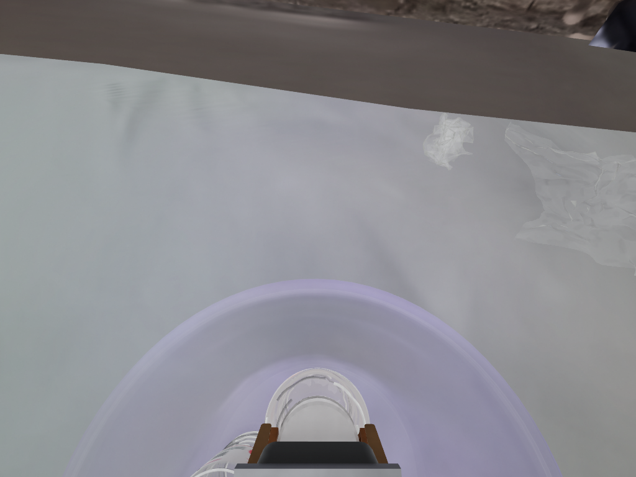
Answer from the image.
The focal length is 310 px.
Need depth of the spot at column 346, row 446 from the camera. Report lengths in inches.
About 2.5 in from the camera.

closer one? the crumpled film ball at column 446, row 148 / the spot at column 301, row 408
The spot at column 301, row 408 is closer to the camera.

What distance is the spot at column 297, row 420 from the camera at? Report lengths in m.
Depth: 0.124 m.

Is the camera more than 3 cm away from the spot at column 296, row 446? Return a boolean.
True

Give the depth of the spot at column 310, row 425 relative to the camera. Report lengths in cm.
The depth is 12.3 cm.

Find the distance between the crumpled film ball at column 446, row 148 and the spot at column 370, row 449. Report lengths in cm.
Roughly 40.3 cm in a straight line.

